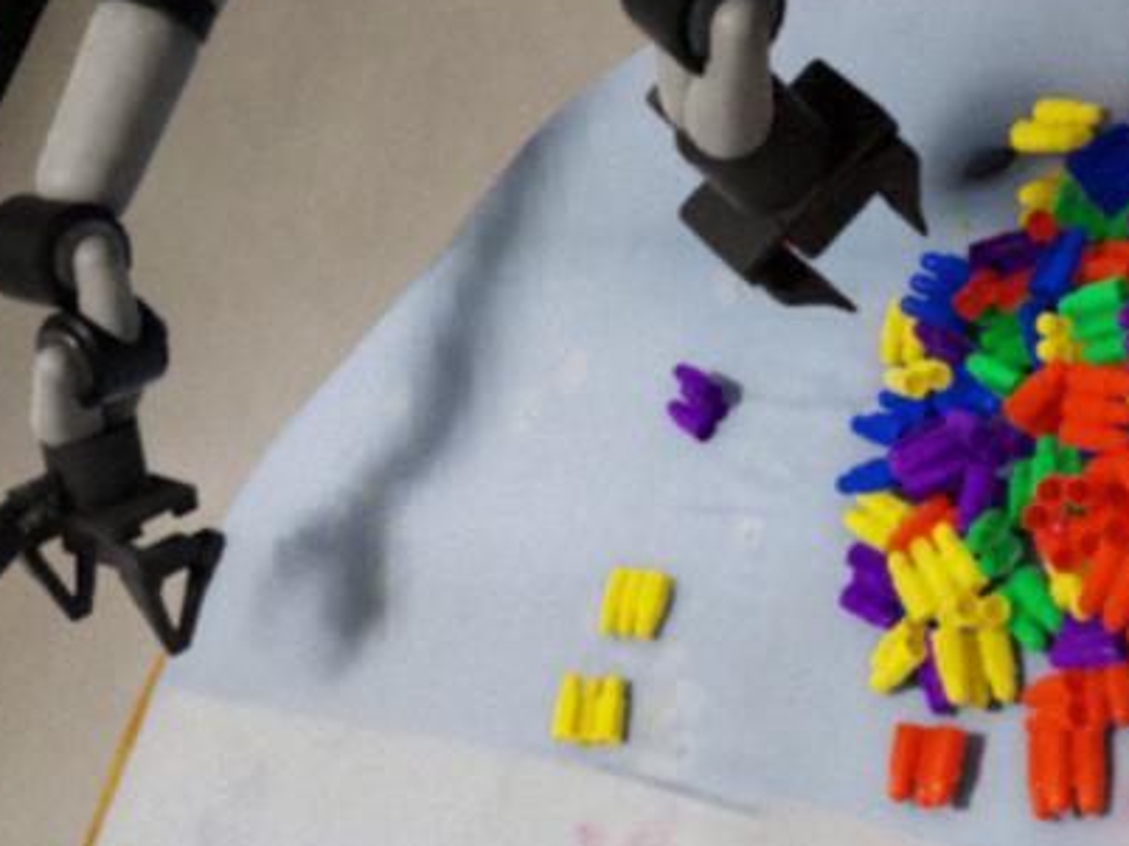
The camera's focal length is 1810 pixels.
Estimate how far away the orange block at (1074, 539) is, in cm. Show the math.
Actual span: about 4.3 cm
Opposite edges: (1042, 558), (1123, 513)
Span in the image = sqrt((1123 - 1042)^2 + (558 - 513)^2) = 93 px
Distance = focal length * actual span / span in the image = 1810 * 4.3 / 93 = 83.7 cm
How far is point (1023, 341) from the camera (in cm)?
94.9
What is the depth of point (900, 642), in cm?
91.2
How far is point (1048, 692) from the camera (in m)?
0.86
